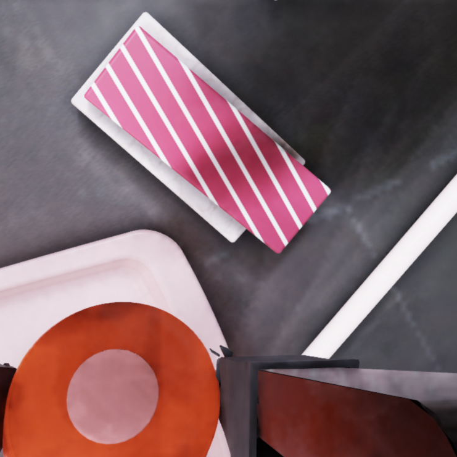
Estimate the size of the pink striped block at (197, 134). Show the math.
Real span ≈ 7.8 cm
Edge pixels: (107, 55), (302, 226)
Apparent span = √((302 − 107)² + (226 − 55)²) = 259 px
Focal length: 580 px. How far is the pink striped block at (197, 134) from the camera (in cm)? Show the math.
Distance from the camera = focal length × real span / apparent span = 580 × 7.8 / 259 = 17.5 cm
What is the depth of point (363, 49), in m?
0.200
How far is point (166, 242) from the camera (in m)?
0.195
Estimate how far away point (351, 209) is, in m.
0.210
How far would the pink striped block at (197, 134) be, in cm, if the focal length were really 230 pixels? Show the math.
Distance from the camera = focal length × real span / apparent span = 230 × 7.8 / 259 = 6.9 cm
